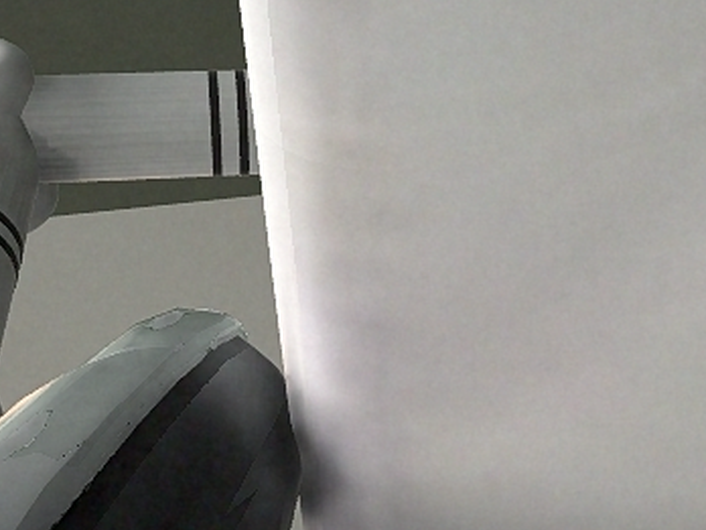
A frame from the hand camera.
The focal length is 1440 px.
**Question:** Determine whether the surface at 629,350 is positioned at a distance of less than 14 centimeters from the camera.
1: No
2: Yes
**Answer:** 2: Yes

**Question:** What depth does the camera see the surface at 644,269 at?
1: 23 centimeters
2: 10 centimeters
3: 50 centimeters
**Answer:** 2: 10 centimeters

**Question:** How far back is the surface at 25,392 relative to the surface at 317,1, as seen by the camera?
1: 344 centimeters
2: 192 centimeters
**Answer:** 2: 192 centimeters

